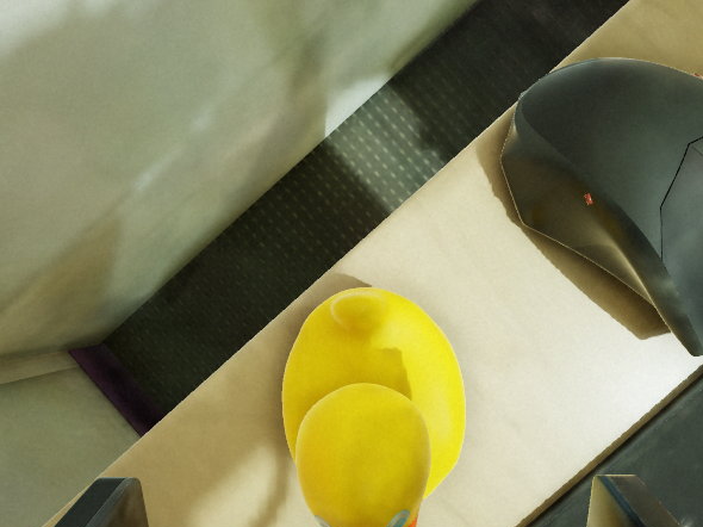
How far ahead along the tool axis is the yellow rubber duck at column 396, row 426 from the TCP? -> 0.006 metres ahead.
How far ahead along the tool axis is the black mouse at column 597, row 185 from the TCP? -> 0.047 metres ahead.
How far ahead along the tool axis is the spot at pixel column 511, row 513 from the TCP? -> 0.049 metres ahead.
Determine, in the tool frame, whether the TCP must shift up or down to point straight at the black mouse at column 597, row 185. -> You'd move up.
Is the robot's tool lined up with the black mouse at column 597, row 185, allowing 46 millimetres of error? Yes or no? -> no
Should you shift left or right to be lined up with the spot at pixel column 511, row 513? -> Right, that's it.
